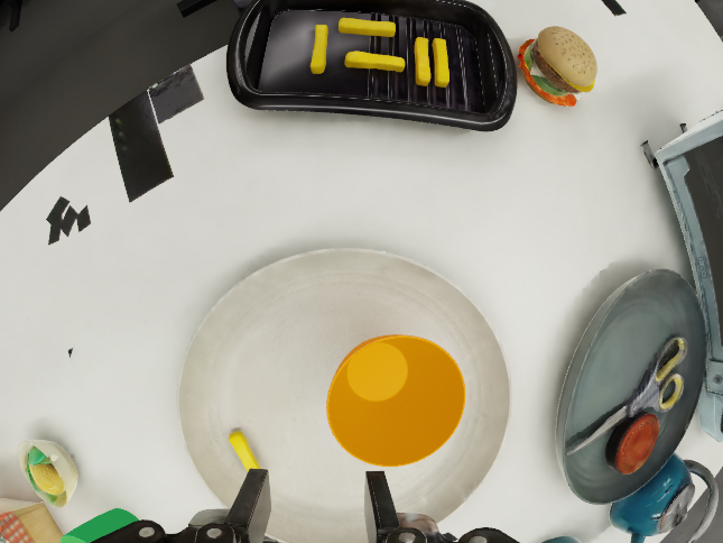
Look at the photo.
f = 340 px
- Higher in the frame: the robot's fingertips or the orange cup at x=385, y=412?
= the orange cup at x=385, y=412
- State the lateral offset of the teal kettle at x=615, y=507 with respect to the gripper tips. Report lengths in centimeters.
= right: 34.2
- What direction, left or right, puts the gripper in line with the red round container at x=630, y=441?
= right
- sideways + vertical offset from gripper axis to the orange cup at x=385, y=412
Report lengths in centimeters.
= right: 4.4, then down: 1.3
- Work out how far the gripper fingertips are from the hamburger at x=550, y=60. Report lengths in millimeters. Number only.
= 352
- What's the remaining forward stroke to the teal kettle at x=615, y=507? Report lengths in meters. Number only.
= 0.129
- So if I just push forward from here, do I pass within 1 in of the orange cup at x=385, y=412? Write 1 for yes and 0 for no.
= 0
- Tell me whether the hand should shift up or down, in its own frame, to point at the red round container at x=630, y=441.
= down
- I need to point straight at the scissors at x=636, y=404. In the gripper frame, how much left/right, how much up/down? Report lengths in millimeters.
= right: 322, then down: 55
